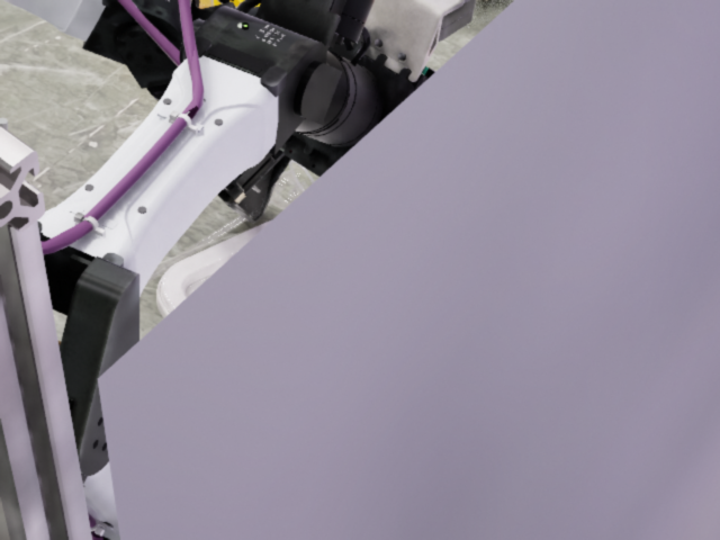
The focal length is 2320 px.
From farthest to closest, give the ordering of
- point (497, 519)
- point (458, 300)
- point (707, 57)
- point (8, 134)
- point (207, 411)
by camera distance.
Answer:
1. point (497, 519)
2. point (707, 57)
3. point (458, 300)
4. point (207, 411)
5. point (8, 134)

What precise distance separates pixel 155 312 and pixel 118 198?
1.793 feet

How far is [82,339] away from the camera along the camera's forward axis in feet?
4.062

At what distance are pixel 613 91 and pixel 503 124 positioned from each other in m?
0.089

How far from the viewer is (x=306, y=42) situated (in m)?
1.390

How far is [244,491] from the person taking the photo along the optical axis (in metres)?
0.822

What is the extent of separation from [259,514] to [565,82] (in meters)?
0.196

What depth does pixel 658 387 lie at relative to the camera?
1.184 m

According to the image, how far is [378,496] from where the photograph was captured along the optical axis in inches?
36.80

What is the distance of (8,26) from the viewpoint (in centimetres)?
200.7

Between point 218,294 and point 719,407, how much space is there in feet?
2.086

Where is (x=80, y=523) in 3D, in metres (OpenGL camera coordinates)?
(-0.102, -0.093, -0.848)

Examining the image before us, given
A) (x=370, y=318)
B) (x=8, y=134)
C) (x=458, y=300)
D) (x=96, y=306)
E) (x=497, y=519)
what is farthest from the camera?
(x=96, y=306)

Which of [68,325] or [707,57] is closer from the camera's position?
[707,57]

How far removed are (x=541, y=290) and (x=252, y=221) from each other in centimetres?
90.0

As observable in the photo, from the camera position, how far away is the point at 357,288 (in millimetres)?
810

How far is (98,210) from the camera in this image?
1263 millimetres

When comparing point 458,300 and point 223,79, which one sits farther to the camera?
point 223,79

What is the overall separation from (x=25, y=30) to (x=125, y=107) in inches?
5.01

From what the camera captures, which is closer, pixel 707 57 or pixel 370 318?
pixel 370 318

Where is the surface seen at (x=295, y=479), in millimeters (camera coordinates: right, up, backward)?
(-24, -77, -854)

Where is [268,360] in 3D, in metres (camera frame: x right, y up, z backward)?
(-0.031, -0.030, -0.781)

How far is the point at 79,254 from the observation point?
1.254 metres
